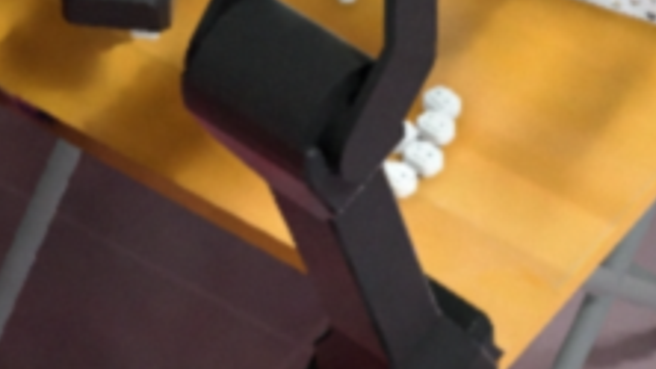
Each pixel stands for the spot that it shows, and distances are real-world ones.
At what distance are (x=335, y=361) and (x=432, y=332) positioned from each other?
56 millimetres

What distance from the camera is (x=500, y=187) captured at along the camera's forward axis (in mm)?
1455

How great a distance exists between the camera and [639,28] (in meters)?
1.551

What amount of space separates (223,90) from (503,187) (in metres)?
0.497

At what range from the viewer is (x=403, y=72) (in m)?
0.970

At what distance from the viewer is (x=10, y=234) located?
6.914ft

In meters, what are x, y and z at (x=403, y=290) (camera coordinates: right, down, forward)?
(0.033, 0.047, 1.121)

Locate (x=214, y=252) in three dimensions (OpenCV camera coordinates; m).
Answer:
(-0.094, 0.056, 2.097)

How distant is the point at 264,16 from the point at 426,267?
17.61 inches

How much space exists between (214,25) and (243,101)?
0.034m

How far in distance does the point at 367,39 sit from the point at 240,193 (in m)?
0.149

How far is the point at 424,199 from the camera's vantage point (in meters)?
1.447

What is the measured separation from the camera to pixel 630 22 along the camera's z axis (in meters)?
1.554

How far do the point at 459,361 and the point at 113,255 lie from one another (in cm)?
94.7

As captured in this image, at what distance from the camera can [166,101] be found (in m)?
1.499

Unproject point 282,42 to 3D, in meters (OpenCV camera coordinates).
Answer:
(-0.018, -0.054, 0.975)

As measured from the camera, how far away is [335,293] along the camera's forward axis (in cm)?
112.0

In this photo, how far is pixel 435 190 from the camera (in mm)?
1452
